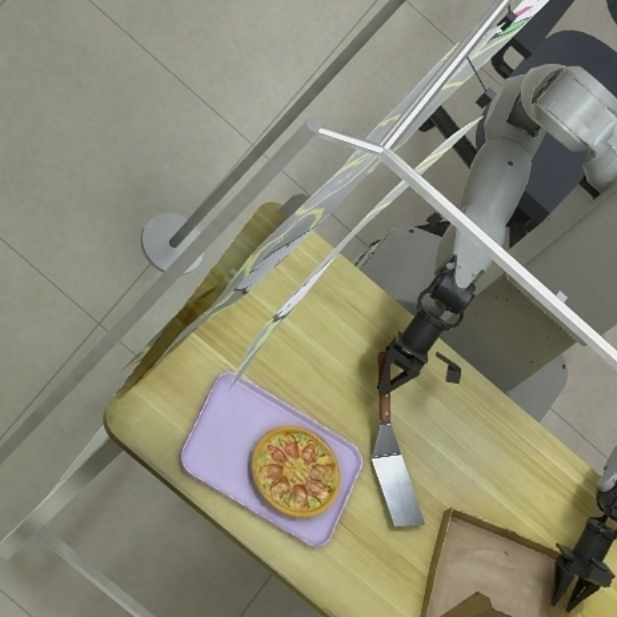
| width (the round pizza at [312, 484]) | 0.17 metres. |
| lens-to-metal spatula distance | 4.59 metres. |
